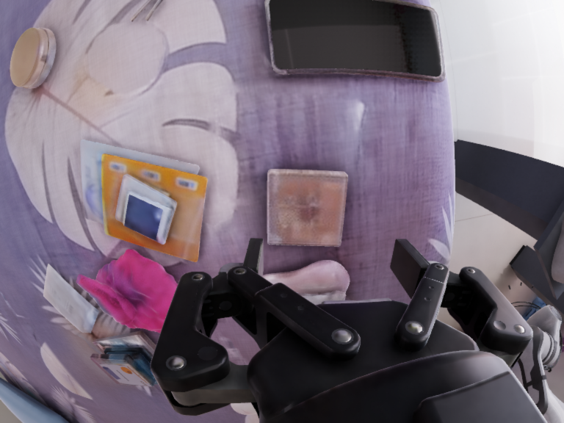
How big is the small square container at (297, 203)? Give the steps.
Real size ≈ 6.7 cm
Edge pixels: (267, 206), (344, 208)
Size in the image = sqrt((344 - 267)^2 + (208 - 206)^2) = 77 px
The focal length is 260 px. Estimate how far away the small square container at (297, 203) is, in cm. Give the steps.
Depth = focal length * real size / size in the image = 260 * 6.7 / 77 = 22.6 cm
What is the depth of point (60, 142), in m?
0.223
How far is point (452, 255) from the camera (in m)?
0.763
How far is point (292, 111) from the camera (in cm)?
21.1
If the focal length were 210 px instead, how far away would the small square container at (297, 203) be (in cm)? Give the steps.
Depth = focal length * real size / size in the image = 210 * 6.7 / 77 = 18.3 cm
